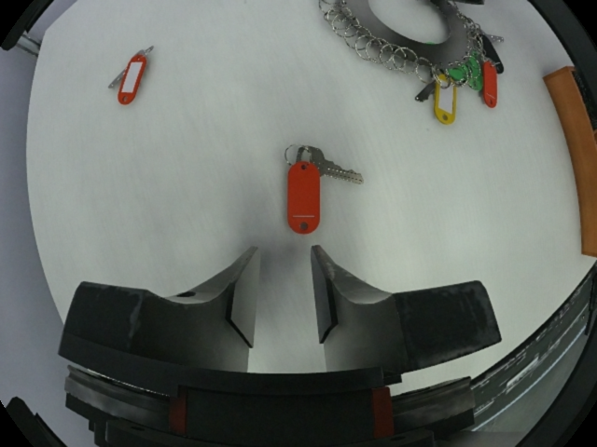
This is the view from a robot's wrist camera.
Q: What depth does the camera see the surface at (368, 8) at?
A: 144 millimeters.
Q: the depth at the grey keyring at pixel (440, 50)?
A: 145 millimeters.
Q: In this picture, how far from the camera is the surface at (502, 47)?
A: 152 millimeters.
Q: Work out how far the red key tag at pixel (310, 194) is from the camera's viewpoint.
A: 159 millimeters.
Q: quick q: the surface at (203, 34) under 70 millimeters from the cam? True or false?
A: False.
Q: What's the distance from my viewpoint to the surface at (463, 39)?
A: 143 millimeters.
